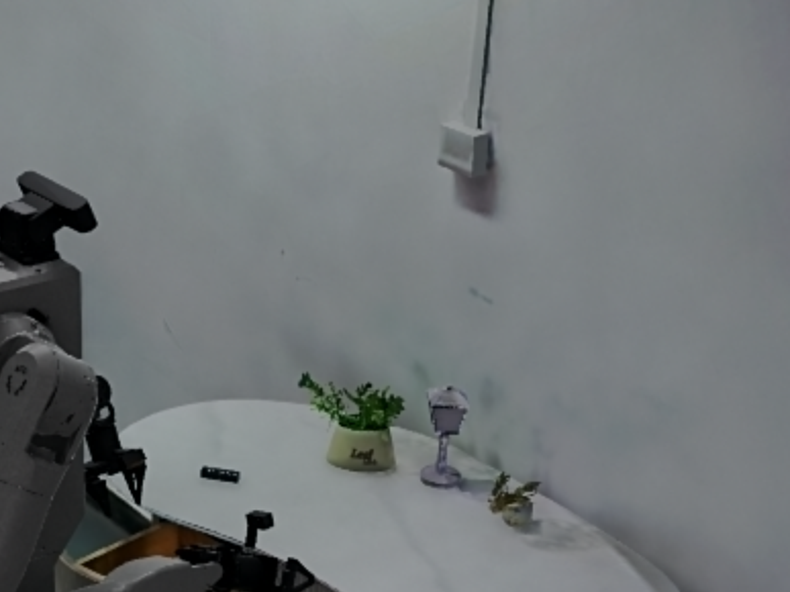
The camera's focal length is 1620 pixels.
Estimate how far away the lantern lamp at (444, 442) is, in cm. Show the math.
True size ≈ 19.8 cm
Endpoints: (441, 489), (449, 386)
Size in pixels = sqrt((449 - 441)^2 + (489 - 386)^2) = 103 px
Distance = focal length * true size / size in pixels = 1620 * 19.8 / 103 = 311.4 cm
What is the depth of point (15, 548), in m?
2.253
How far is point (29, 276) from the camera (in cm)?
235.3
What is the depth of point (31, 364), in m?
2.241
